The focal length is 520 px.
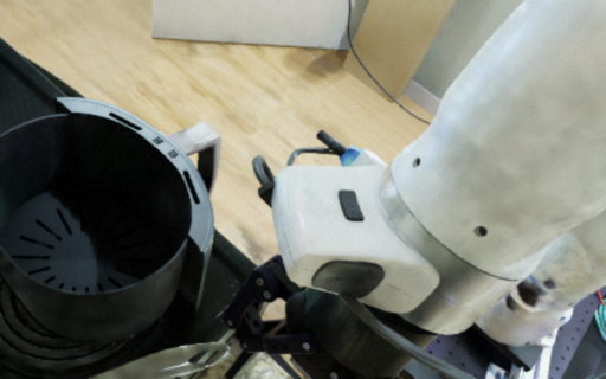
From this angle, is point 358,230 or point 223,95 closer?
point 358,230

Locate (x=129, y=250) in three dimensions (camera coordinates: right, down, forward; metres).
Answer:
(-0.201, 0.071, 0.600)

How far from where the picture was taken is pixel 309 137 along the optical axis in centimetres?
219.5

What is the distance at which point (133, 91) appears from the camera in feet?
6.85

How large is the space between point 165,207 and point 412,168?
41.1cm

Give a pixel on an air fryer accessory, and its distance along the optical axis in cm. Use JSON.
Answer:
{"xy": [90, 248], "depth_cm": 58.9}

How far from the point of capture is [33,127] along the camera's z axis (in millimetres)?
533

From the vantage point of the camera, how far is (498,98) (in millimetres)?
205

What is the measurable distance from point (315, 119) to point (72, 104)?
5.783ft

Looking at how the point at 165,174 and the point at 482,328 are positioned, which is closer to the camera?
the point at 165,174

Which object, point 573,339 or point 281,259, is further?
point 573,339

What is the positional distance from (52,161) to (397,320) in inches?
18.55

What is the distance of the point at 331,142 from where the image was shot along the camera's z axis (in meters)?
0.38

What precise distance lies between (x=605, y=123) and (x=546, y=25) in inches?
1.68

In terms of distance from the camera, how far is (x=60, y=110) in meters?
0.56

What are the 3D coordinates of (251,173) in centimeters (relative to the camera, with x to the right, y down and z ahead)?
(-19.9, -6.2, 200.1)

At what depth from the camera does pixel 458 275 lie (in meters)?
0.23

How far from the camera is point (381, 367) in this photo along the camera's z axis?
0.29 meters
